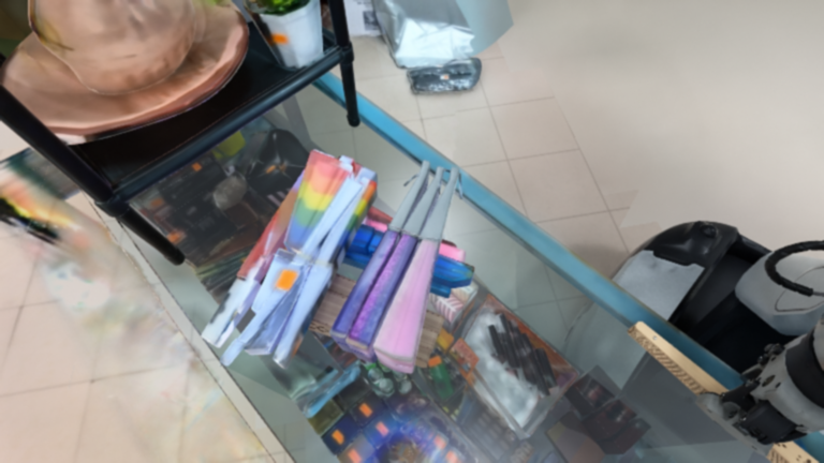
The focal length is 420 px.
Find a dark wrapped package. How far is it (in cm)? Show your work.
Position in the image: (436, 80)
Endpoints: (413, 84), (480, 71)
Apparent span = sqrt((480 - 413)^2 + (84 - 71)^2) = 68 px
True span ≈ 32.3 cm
Depth = focal length * true span / apparent span = 420 * 32.3 / 68 = 199.5 cm
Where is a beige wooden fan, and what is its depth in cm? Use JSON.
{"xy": [650, 344], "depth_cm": 43.8}
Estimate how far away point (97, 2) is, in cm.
35.1
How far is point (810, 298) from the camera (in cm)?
62.0
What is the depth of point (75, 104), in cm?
41.6
